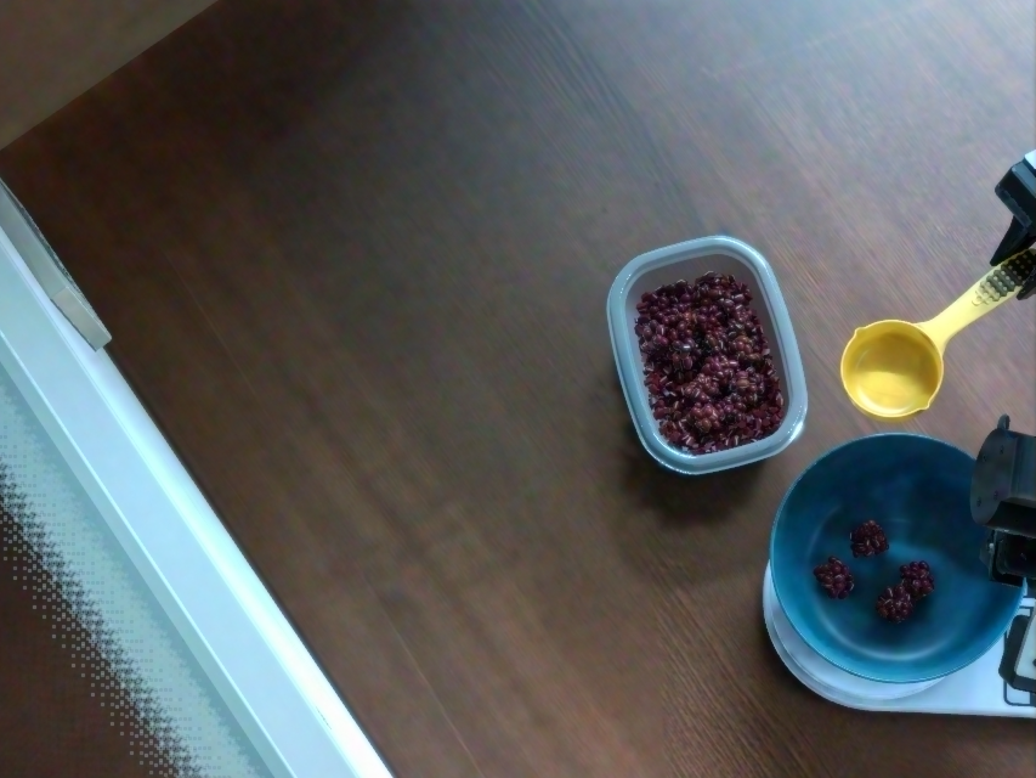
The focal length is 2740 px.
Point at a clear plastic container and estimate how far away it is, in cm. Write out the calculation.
Position in the image: (620, 303)
Edge pixels: (676, 244), (737, 466)
Size in the image = √((737 − 676)² + (466 − 244)²) = 230 px
True size ≈ 16.2 cm
Depth = focal length × true size / size in the image = 2740 × 16.2 / 230 = 193.0 cm
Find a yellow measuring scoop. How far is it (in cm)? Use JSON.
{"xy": [872, 379], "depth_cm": 176.8}
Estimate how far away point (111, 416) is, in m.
1.61
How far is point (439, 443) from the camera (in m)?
1.96
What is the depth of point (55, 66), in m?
2.00
